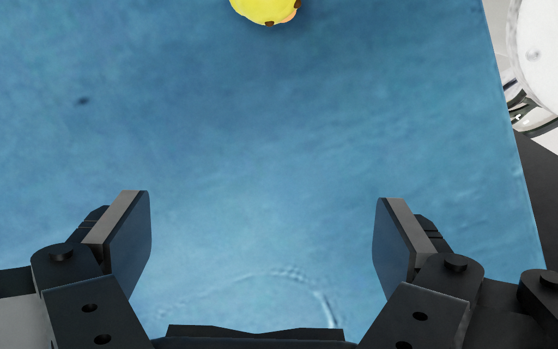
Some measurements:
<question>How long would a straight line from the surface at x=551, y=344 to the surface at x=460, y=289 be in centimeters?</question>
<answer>2.2 cm</answer>
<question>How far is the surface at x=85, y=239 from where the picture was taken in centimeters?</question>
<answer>11.8 cm</answer>
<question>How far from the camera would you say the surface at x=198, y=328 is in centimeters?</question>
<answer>9.0 cm</answer>
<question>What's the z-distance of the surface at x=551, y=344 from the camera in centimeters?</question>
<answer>10.3 cm</answer>
